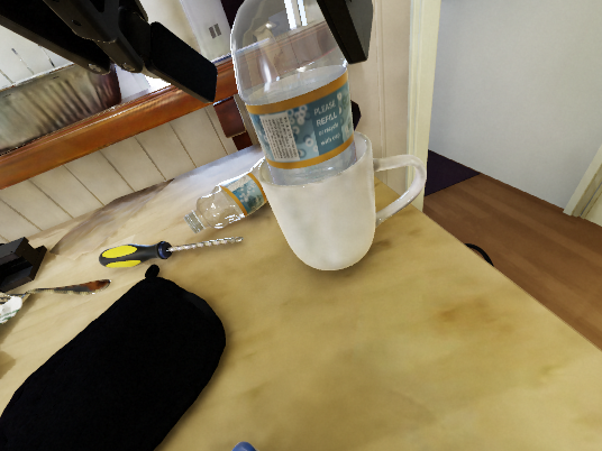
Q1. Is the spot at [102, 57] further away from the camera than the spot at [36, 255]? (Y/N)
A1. N

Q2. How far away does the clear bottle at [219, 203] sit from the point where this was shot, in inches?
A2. Roughly 10.8 in.

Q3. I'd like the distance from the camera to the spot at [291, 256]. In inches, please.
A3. Roughly 9.5 in from the viewpoint.

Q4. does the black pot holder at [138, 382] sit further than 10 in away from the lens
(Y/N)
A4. N

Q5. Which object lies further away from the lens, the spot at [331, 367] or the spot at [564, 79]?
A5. My answer is the spot at [564, 79].

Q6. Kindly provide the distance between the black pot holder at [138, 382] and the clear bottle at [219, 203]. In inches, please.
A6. Looks like 7.1 in.

